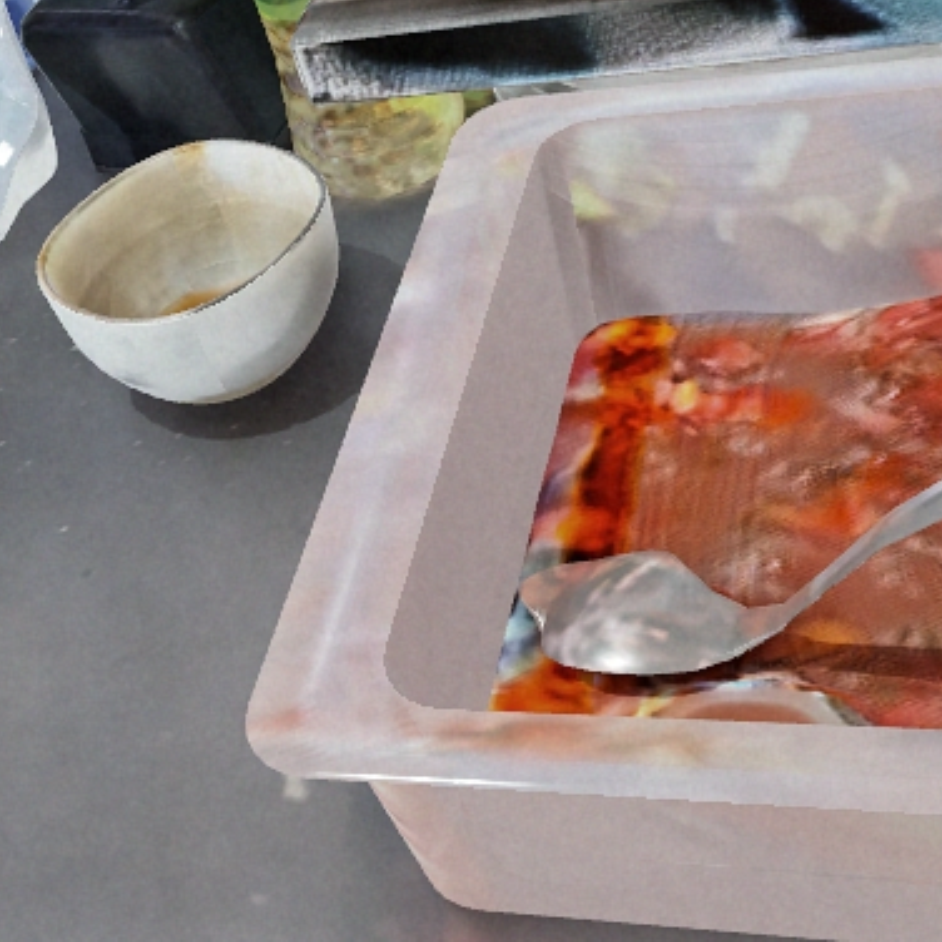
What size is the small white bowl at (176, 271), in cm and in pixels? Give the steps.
Real size ≈ 11.4 cm
Edge pixels: (82, 353), (327, 189)
Apparent size = sqrt((327 - 82)^2 + (353 - 189)^2) = 295 px
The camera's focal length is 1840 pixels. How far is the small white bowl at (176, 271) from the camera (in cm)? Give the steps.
Distance = focal length * real size / apparent size = 1840 * 11.4 / 295 = 71.1 cm
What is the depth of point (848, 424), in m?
0.588
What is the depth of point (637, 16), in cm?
60.3
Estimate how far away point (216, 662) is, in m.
0.633
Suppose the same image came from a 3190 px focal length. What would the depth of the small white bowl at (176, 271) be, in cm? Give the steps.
Distance = focal length * real size / apparent size = 3190 * 11.4 / 295 = 123.3 cm
